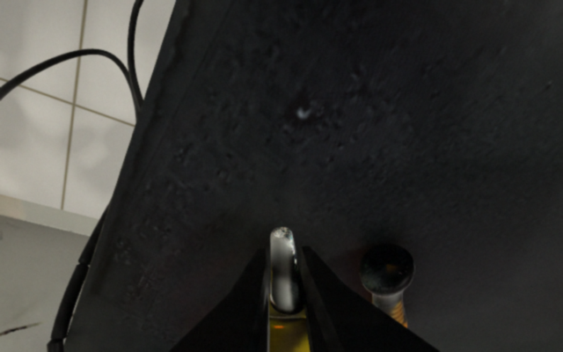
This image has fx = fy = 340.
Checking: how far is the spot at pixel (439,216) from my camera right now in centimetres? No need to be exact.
13 cm
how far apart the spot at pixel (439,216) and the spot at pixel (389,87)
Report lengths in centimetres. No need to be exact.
6 cm
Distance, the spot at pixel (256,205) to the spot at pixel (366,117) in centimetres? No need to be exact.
5 cm
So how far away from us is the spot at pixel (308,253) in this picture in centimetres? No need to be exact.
10 cm
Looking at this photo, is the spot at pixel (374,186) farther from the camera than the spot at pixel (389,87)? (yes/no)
yes
